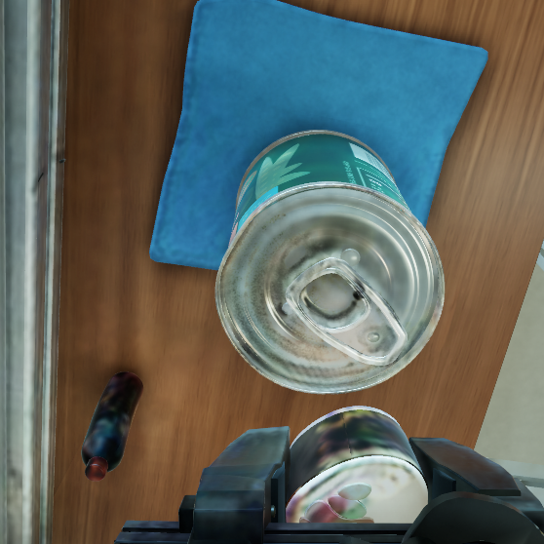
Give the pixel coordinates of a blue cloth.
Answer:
[345,77]

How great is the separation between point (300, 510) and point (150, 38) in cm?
18.3

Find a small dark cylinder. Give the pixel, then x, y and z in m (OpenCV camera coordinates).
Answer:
(121,395), at (-0.065, 0.053, 0.295)

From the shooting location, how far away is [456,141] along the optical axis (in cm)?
27.1

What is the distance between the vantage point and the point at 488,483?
0.14 meters

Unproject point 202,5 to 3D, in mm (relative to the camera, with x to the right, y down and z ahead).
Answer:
(-25, -96, 248)

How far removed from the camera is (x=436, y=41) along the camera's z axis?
0.25m

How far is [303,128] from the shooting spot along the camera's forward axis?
0.26 meters

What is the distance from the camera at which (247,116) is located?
262 mm

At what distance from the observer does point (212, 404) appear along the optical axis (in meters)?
0.32

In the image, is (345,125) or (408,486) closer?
(408,486)

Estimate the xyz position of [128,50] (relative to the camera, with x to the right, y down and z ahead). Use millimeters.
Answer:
(-54, -84, 260)

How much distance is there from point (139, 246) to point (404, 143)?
117 millimetres

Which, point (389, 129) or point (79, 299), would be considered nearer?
point (389, 129)

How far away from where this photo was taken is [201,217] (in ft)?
0.91

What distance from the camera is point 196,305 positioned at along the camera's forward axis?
0.986 feet

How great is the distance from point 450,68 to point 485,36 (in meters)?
0.02

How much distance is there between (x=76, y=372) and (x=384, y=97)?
0.601ft

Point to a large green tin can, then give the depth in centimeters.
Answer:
[349, 251], 19.8 centimeters

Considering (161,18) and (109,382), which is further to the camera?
(109,382)
